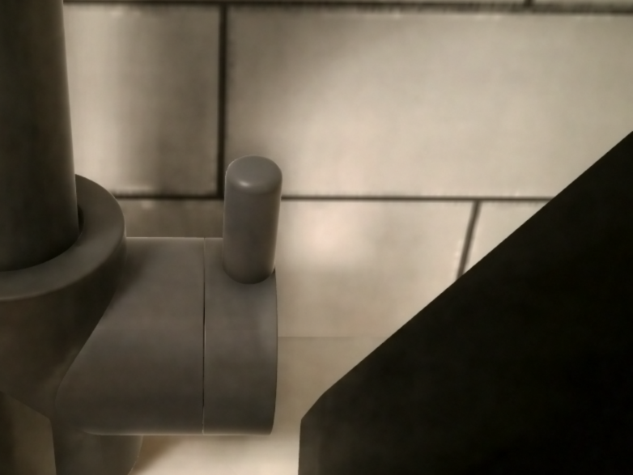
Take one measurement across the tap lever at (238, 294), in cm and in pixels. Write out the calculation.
Physical size ≈ 1.1 cm
Opposite edges: (204, 294), (276, 296)
Size in the image = √((276 - 204)² + (296 - 294)²) = 72 px
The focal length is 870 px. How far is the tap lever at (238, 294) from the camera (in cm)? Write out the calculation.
Distance from the camera = focal length · physical size / size in the image = 870 · 1.1 / 72 = 13.3 cm
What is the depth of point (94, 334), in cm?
12.7
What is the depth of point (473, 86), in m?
0.149
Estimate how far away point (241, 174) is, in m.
0.120
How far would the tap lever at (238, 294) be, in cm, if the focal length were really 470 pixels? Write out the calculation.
Distance from the camera = focal length · physical size / size in the image = 470 · 1.1 / 72 = 7.2 cm
